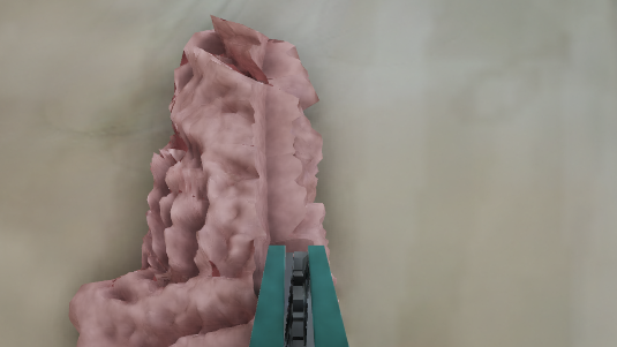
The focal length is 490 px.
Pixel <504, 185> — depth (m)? 0.172 metres
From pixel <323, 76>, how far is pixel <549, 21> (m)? 0.092 metres
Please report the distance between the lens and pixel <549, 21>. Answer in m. 0.193 metres
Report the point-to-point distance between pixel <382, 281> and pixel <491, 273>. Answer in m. 0.036 metres
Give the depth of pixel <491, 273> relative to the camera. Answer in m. 0.162 metres
